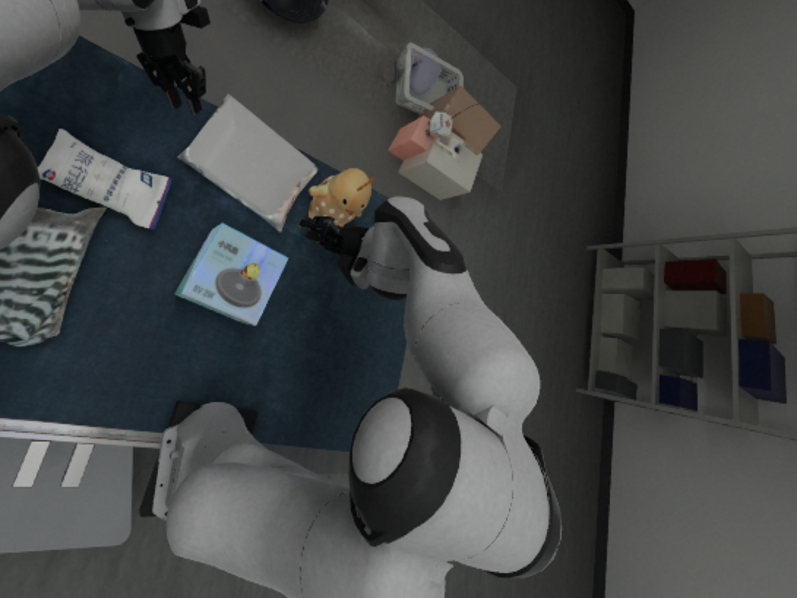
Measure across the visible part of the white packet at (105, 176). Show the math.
True size ~ 8.7 cm
Edges: (94, 201), (113, 159)
Size in the image = sqrt((113 - 94)**2 + (201 - 159)**2) = 46 px
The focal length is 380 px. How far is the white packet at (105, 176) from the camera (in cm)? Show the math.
Distance = focal length * true size / size in the image = 380 * 8.7 / 46 = 71.9 cm
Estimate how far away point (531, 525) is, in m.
0.315
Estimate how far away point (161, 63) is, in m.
0.692
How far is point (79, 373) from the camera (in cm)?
70.7
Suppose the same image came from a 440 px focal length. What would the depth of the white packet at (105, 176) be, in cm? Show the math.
Distance = focal length * true size / size in the image = 440 * 8.7 / 46 = 83.2 cm
